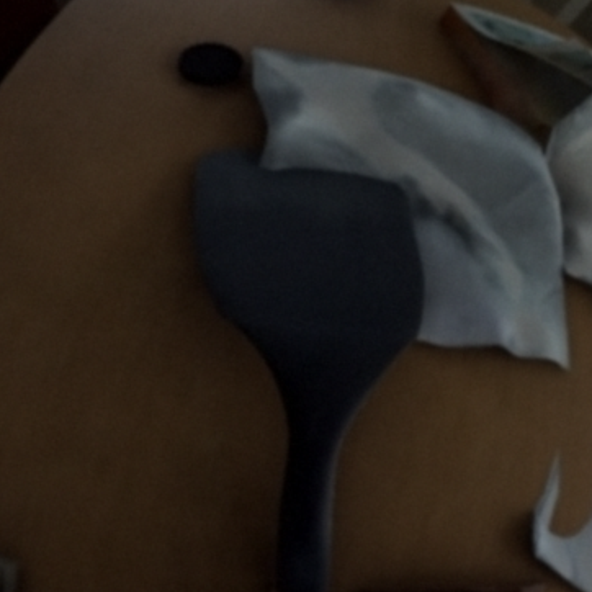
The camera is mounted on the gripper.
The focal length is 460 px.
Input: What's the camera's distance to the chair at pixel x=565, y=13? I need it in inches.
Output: 28.1 inches.
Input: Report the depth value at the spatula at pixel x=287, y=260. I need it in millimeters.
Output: 157 millimeters.
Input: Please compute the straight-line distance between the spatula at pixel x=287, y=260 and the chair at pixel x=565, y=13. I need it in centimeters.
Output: 97.8 centimeters.
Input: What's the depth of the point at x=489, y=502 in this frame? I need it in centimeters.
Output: 17.0 centimeters.
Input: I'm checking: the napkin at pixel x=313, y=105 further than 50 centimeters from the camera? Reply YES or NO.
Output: NO.
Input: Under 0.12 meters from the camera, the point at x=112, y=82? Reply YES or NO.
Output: NO.
